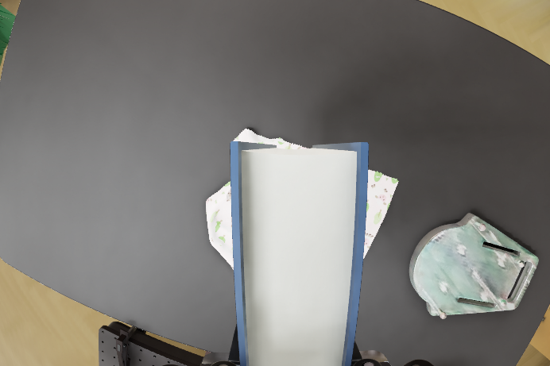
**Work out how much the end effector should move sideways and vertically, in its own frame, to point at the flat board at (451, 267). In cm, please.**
It's 27.8 cm right and 8.9 cm down in the gripper's frame.

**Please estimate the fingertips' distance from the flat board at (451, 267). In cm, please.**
Estimated at 41.1 cm.

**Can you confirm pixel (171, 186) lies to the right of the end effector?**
nope

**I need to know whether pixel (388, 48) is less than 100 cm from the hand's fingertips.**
yep

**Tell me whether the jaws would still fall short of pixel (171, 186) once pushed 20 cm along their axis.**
yep

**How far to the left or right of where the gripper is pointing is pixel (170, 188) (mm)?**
Just about 181 mm left.

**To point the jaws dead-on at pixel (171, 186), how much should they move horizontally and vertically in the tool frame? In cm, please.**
To center pixel (171, 186) on the tool axis, the gripper moves 17.9 cm left and 4.3 cm up.

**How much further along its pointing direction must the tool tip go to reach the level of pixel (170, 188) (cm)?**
32.6 cm forward.

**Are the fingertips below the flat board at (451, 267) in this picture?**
Yep.

